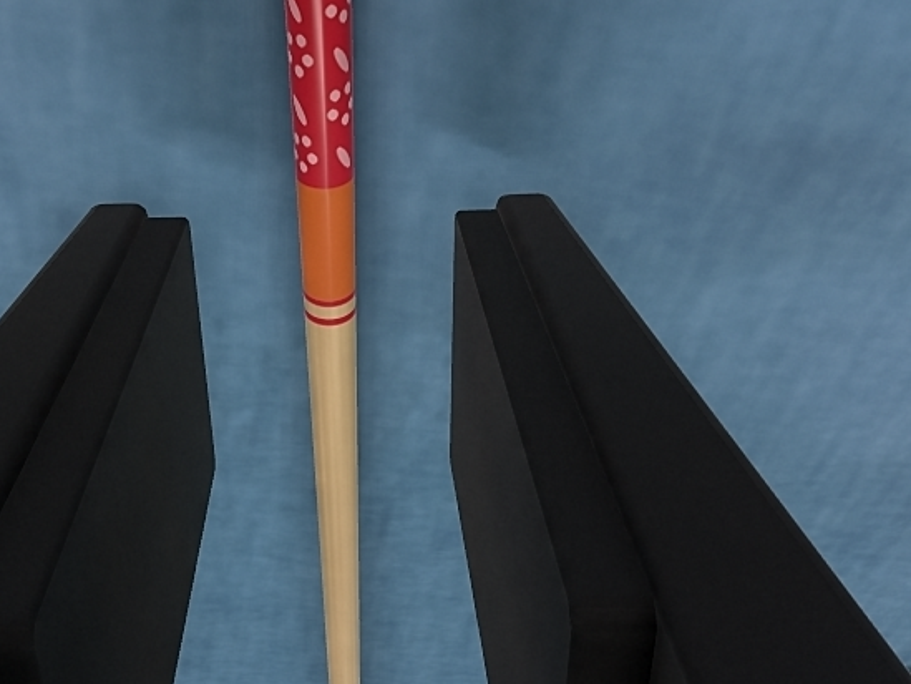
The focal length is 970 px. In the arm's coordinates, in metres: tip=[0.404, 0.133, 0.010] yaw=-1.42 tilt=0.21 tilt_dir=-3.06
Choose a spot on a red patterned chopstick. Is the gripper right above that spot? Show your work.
Red patterned chopstick: at (326, 141)
Spot straight below the gripper: (332, 183)
Offset right in the picture: about 0.000 m
Offset up in the picture: about 0.005 m
Picture right, in the arm's axes = (cos(yaw), sin(yaw)) = (cos(-1.42), sin(-1.42)) = (0.150, -0.989)
Picture up, in the arm's axes = (-sin(yaw), cos(yaw)) = (0.989, 0.150)
Move = offset right * picture right + offset up * picture up = 0.000 * (0.150, -0.989) + 0.005 * (0.989, 0.150) = (0.005, 0.001) m
Target = tip + move = (0.404, 0.133) + (0.005, 0.001) = (0.409, 0.134) m
Length of the move = sqrt(0.005^2 + 0.001^2) = 0.005 m
Lined up (within 0.02 m)? 0.005 < 0.02, so yes
